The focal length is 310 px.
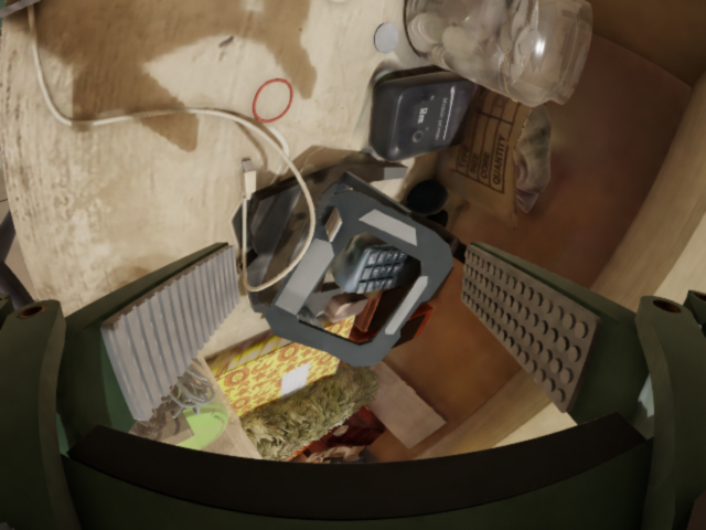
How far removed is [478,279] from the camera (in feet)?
0.31

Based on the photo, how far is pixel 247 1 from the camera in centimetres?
12.4

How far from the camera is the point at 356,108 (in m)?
0.24

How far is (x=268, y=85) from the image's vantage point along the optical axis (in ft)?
0.57

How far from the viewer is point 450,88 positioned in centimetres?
23.7

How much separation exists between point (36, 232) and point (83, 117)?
0.246ft

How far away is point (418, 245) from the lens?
0.744 ft

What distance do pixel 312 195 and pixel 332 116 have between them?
6.8cm

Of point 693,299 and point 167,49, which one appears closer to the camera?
point 693,299

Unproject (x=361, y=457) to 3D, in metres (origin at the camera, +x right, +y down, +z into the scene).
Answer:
(0.027, 0.636, 0.877)

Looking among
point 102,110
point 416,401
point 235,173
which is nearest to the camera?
point 102,110

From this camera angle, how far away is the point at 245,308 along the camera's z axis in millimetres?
295

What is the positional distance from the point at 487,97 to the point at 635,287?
0.798ft

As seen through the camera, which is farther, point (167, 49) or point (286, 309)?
point (286, 309)

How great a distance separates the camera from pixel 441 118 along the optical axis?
25.9cm

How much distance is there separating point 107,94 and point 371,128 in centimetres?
21.6

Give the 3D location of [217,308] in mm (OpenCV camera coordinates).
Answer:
(-42, 14, 89)
